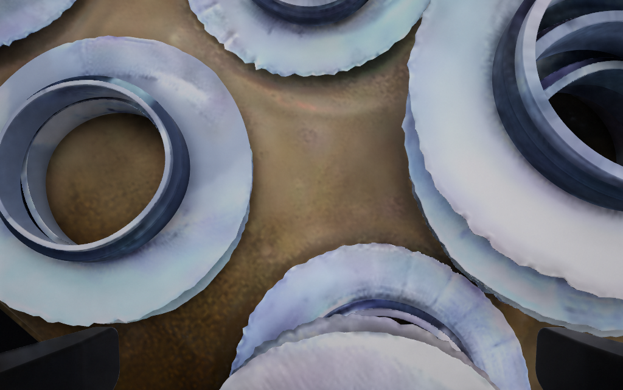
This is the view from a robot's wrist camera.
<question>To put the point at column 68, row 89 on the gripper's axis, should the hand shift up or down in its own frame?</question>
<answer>Go up.</answer>
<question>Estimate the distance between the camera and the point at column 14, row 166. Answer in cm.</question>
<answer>I'd estimate 15.7 cm.</answer>
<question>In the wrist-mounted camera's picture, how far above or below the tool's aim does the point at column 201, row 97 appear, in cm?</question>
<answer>Move 6.1 cm up.</answer>
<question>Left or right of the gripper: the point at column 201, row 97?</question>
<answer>For the point at column 201, row 97, it's left.</answer>
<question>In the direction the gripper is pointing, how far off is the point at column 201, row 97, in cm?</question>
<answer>Close to 8.6 cm.</answer>
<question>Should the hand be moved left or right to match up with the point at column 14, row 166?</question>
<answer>That's left.</answer>
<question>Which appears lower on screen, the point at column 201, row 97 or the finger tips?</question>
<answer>The finger tips are lower in the picture.</answer>
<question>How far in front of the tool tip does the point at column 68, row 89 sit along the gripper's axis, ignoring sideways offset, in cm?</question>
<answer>Roughly 7.7 cm.</answer>
